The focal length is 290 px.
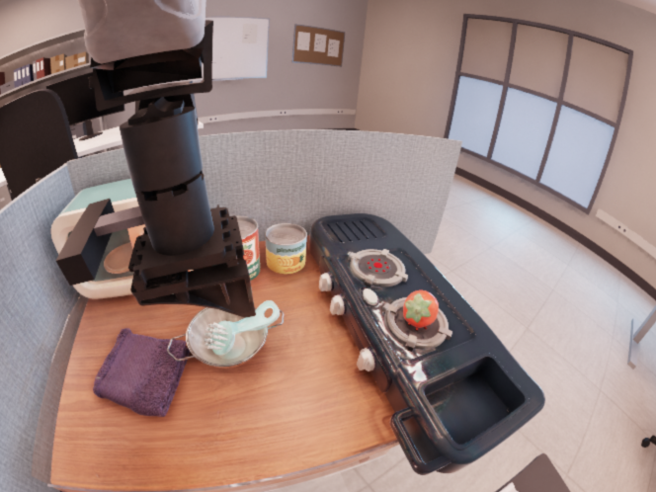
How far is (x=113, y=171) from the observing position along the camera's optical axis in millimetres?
361

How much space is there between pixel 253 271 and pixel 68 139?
3.373 ft

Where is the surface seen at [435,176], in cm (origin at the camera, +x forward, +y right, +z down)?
(58.7, 23.3, -15.3)

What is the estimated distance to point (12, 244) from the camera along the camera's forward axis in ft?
0.68

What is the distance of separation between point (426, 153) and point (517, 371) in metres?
0.44

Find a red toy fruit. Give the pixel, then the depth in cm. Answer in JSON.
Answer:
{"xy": [418, 311], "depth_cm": 29.3}

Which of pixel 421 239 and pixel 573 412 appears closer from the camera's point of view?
pixel 421 239

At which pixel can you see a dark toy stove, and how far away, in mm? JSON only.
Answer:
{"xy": [449, 363], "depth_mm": 274}

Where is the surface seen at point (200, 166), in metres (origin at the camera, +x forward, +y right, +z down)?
(0.191, -0.093, -0.059)

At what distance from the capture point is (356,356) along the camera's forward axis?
0.33 m

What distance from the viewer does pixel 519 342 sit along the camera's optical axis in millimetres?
1229

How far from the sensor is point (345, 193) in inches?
21.19

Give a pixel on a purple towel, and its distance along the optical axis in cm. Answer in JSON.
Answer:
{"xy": [137, 376], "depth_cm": 25.4}

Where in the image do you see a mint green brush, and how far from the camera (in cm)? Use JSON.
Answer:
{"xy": [229, 329], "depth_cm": 30.6}

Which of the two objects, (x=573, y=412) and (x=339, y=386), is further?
(x=573, y=412)

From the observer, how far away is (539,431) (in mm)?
800

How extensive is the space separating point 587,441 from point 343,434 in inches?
56.15

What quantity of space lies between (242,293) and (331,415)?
155 millimetres

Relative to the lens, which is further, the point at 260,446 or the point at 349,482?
the point at 349,482

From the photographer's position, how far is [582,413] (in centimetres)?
82.4

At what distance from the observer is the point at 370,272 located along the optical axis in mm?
398
